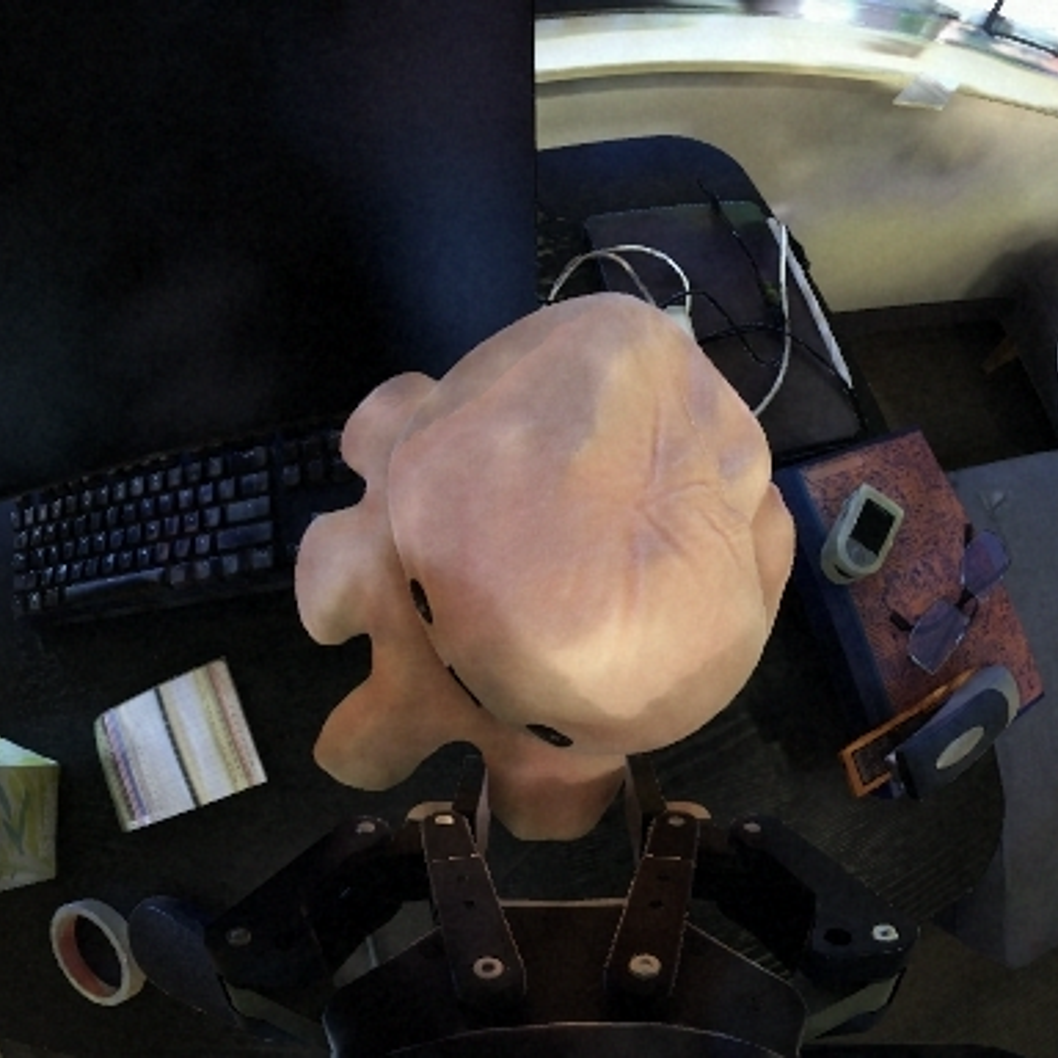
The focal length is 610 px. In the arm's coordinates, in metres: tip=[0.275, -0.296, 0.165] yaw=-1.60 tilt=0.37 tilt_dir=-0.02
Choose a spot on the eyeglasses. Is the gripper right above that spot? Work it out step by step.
Eyeglasses: at (982, 574)
Going straight down, the gripper lands at: (553, 742)
Gap right in the image ≈ 0.308 m
Gap up in the image ≈ 0.097 m
Image right, in the arm's axes = (cos(yaw), sin(yaw)) = (cos(-1.60), sin(-1.60)) = (-0.029, -1.000)
Image up, in the arm's axes = (-sin(yaw), cos(yaw)) = (1.000, -0.029)
Move = gap right * image right + gap up * image up = 0.308 * (-0.029, -1.000) + 0.097 * (1.000, -0.029) = (0.088, -0.311) m
Goal = tip + move = (0.275, -0.296) + (0.088, -0.311) = (0.363, -0.607) m
Length of the move = sqrt(0.088^2 + (-0.311)^2) = 0.323 m
Lined up (within 0.02 m)? 0.323 >= 0.02, so no
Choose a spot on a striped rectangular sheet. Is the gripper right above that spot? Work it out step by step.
Striped rectangular sheet: at (166, 748)
Going straight down, the gripper lands at: (553, 742)
Gap right in the image ≈ -0.298 m
Gap up in the image ≈ -0.027 m
Image right, in the arm's axes = (cos(yaw), sin(yaw)) = (cos(-1.60), sin(-1.60)) = (-0.029, -1.000)
Image up, in the arm's axes = (-sin(yaw), cos(yaw)) = (1.000, -0.029)
Move = gap right * image right + gap up * image up = -0.298 * (-0.029, -1.000) + (-0.027) * (1.000, -0.029) = (-0.018, 0.299) m
Goal = tip + move = (0.275, -0.296) + (-0.018, 0.299) = (0.257, 0.003) m
Length of the move = sqrt((-0.018)^2 + 0.299^2) = 0.300 m
Lined up (within 0.02 m)? 0.300 >= 0.02, so no
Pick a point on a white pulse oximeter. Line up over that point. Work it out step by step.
White pulse oximeter: at (855, 549)
Going straight down, the gripper lands at: (553, 742)
Gap right in the image ≈ 0.187 m
Gap up in the image ≈ 0.112 m
Image right, in the arm's axes = (cos(yaw), sin(yaw)) = (cos(-1.60), sin(-1.60)) = (-0.029, -1.000)
Image up, in the arm's axes = (-sin(yaw), cos(yaw)) = (1.000, -0.029)
Move = gap right * image right + gap up * image up = 0.187 * (-0.029, -1.000) + 0.112 * (1.000, -0.029) = (0.107, -0.190) m
Goal = tip + move = (0.275, -0.296) + (0.107, -0.190) = (0.382, -0.486) m
Length of the move = sqrt(0.107^2 + (-0.190)^2) = 0.218 m
Lined up already (within 0.02 m)? 0.218 >= 0.02, so no
